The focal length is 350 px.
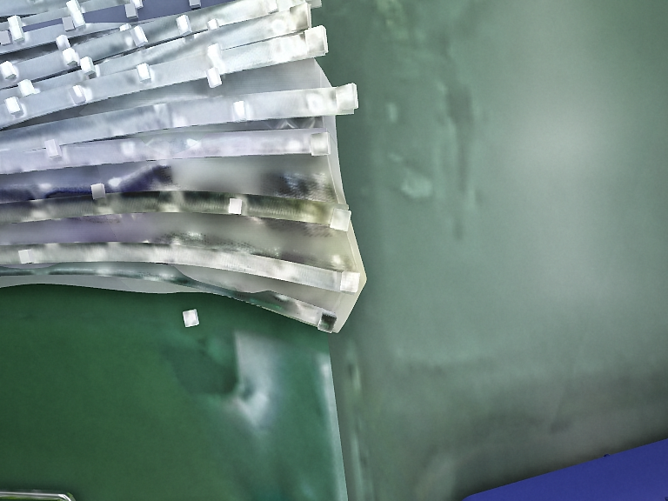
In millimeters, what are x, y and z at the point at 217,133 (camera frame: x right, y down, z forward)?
(-48, -48, 143)

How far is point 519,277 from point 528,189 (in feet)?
0.177

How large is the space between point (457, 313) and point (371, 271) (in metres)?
0.058

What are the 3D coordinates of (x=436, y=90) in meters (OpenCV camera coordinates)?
(0.060, -0.093, 0.203)

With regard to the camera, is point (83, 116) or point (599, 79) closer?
point (83, 116)

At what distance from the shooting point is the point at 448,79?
0.203 metres

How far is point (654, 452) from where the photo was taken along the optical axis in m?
0.208

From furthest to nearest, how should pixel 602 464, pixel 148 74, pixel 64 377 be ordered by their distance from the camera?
pixel 602 464, pixel 64 377, pixel 148 74

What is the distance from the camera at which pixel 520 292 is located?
212 millimetres

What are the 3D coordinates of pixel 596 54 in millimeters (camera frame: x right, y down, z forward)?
(159, -119, 211)

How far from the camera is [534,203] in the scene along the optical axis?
0.693ft

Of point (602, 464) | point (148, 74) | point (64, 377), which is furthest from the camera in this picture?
point (602, 464)

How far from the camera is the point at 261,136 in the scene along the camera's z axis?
14.1 cm

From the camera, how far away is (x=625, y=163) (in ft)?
0.708

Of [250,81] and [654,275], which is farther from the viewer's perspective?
[654,275]

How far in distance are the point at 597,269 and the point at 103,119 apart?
0.906 ft

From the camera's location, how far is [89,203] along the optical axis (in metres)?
0.146

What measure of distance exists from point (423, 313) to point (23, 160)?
20.7 centimetres

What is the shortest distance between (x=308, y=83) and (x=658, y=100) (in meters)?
0.226

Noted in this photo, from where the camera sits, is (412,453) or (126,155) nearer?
(126,155)

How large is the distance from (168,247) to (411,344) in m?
0.143

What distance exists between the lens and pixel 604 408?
0.724 ft

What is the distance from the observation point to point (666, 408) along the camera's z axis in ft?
0.738
